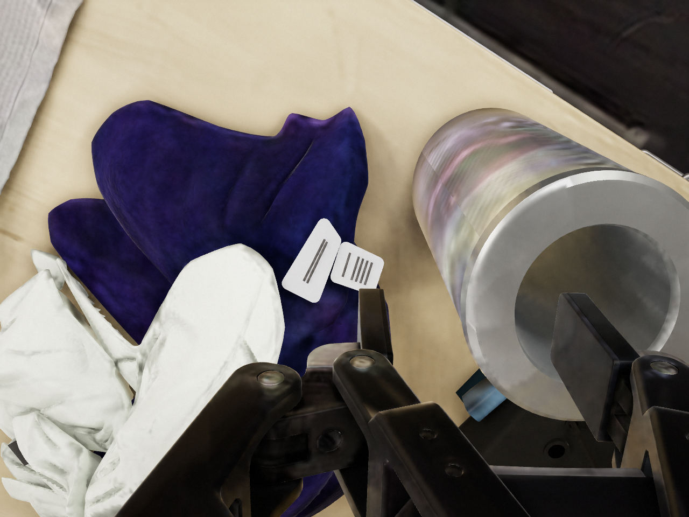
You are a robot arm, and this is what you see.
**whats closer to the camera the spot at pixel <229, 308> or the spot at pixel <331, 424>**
the spot at pixel <331, 424>

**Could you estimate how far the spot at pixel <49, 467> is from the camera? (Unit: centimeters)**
33.3 centimeters

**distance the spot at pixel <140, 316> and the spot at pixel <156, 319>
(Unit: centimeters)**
2.9 centimeters

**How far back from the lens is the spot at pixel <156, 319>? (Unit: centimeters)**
32.8 centimeters

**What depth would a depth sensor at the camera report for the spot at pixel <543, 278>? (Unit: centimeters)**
30.9 centimeters

